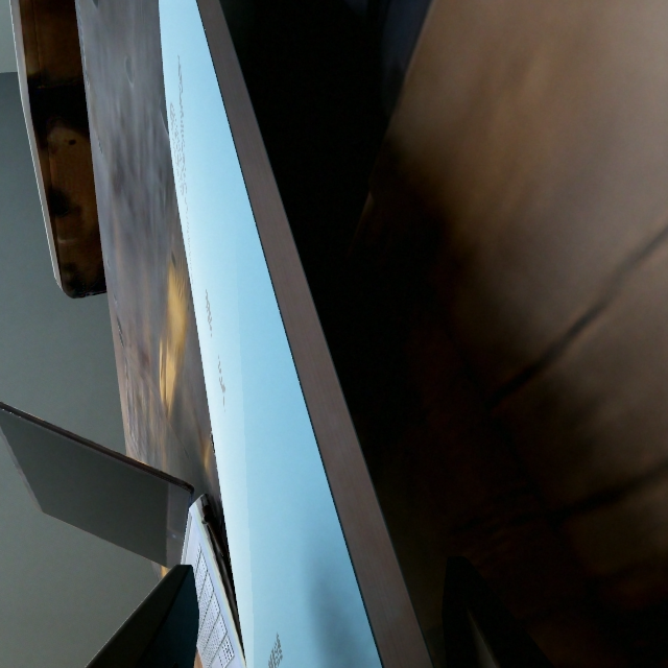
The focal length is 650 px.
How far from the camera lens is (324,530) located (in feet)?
0.329

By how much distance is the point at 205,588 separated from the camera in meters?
0.609

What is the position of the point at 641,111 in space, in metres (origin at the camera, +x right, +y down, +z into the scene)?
(0.052, -0.037, 0.109)

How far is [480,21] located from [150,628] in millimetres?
131

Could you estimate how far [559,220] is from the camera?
131mm

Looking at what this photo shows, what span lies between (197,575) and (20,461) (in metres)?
0.239

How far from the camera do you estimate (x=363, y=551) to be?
3.61 inches

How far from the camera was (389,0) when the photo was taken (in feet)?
0.575

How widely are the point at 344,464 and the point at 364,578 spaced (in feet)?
0.060

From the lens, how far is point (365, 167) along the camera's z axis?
20.2cm

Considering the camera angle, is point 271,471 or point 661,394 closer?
point 661,394

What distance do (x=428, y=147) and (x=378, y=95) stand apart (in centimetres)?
3.4

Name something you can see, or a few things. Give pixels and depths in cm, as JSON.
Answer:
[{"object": "light blue booklet", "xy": [302, 506], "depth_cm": 11.4}]

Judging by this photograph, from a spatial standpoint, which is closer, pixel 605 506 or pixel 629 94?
pixel 629 94

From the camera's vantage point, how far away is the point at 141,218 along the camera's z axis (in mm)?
556

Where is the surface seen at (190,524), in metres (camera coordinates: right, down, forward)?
(-0.134, 0.178, 0.609)

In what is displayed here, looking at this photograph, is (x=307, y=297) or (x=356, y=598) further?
(x=307, y=297)

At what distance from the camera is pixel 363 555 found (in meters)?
0.091
